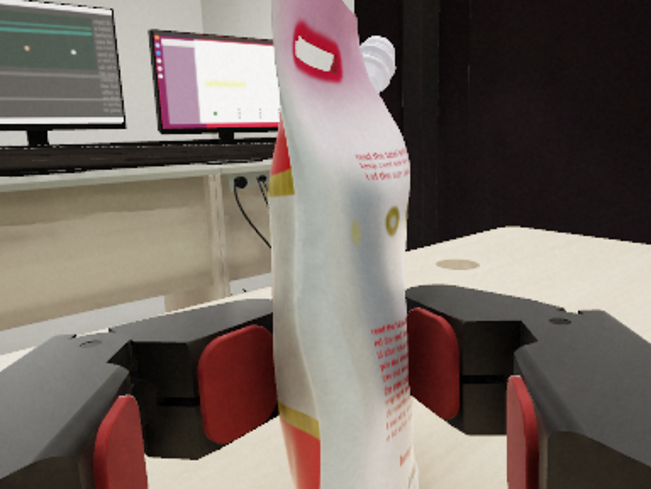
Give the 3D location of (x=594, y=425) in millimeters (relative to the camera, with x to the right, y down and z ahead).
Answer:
(48, 32, 90)

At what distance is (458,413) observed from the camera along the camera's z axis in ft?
0.536

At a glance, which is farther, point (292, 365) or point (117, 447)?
point (292, 365)

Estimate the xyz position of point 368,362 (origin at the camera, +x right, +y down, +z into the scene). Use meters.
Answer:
(0.014, 0.037, 0.161)

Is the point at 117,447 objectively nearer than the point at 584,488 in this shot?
No

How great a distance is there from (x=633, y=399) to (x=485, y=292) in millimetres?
88

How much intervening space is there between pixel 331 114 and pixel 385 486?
5.05 inches

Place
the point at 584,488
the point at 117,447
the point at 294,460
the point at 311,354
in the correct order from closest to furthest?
1. the point at 584,488
2. the point at 117,447
3. the point at 311,354
4. the point at 294,460

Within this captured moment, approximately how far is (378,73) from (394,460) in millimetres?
164

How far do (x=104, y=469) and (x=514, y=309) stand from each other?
123 millimetres

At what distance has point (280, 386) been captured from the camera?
0.172 m

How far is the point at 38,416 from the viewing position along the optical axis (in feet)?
0.354

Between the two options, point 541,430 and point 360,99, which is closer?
point 541,430

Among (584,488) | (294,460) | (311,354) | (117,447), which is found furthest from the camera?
(294,460)

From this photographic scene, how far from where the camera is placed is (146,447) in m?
0.162

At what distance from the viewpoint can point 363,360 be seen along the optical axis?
160mm

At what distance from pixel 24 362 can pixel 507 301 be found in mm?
147

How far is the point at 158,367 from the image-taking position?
0.156m

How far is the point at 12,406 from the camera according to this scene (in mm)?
113

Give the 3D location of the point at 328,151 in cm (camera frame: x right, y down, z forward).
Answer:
(0.1, -2.7, 15.2)

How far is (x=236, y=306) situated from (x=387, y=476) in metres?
0.080

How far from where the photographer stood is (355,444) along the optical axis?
0.160 meters

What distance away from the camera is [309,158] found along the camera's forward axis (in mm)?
143
